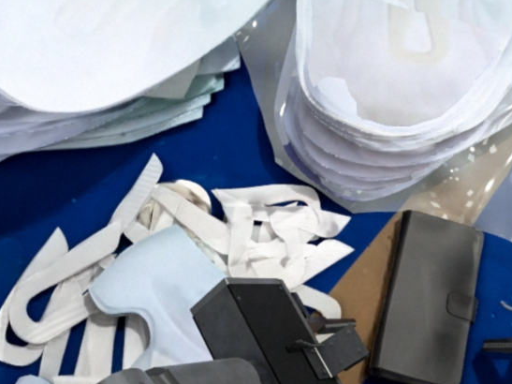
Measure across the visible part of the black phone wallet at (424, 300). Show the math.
Real size ≈ 8.7 cm
Edge pixels: (385, 292), (476, 312)
Size in pixels = √((476 − 385)² + (312 − 292)²) = 93 px
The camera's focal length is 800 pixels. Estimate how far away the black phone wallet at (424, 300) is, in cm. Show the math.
Distance = focal length × real size / size in pixels = 800 × 8.7 / 93 = 74.8 cm
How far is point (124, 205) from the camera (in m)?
0.81
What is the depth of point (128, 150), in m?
0.87
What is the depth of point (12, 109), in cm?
80.7
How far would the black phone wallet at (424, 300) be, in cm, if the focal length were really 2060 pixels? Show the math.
Distance = focal length × real size / size in pixels = 2060 × 8.7 / 93 = 192.7 cm
